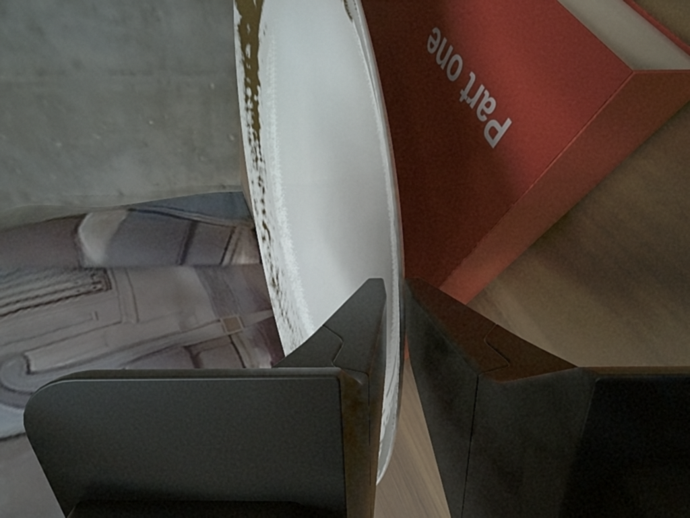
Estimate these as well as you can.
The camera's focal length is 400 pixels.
| pixel (360, 469) depth value (cm) | 5.1 |
| pixel (85, 284) z distance from camera (cm) | 52.4 |
| pixel (437, 132) distance from viewpoint (cm) | 15.0 |
| more remote of pixel (32, 114) and pixel (429, 411) | pixel (32, 114) |
| depth at pixel (298, 63) (cm) | 17.6 |
| pixel (360, 469) to pixel (85, 284) dist (cm) | 58.4 |
